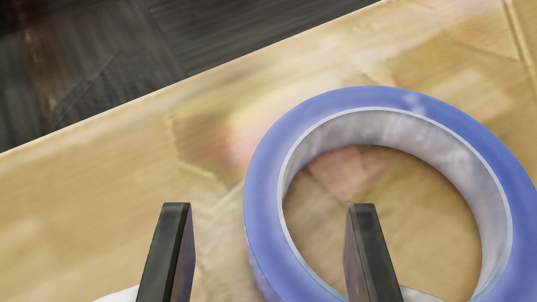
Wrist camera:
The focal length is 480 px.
> Robot, is the blue tape roll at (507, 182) under 70 millimeters from your finger tips? Return JSON.
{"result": false}
> lateral delta fingertips to the surface at (441, 47)
[millimeters] Return JSON. Positive means right.
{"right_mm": 91}
> How far do I need to slide sideways to line up with the surface at (493, 78) in millimeters? Return JSON. Use signs: + is right.
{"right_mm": 111}
